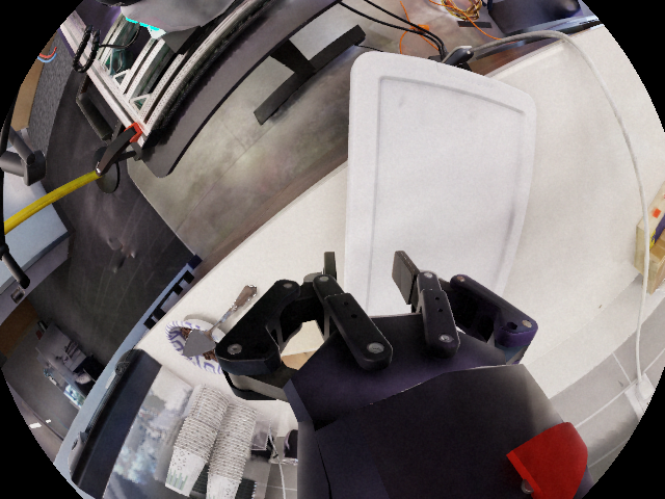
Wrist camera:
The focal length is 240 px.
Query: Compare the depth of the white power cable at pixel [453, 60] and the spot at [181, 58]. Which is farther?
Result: the white power cable at pixel [453, 60]
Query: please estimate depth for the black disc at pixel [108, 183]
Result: 1085 mm
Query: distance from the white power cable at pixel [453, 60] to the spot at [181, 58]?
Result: 525 mm
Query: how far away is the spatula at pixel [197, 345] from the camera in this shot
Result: 342 mm
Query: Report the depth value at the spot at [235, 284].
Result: 319 mm
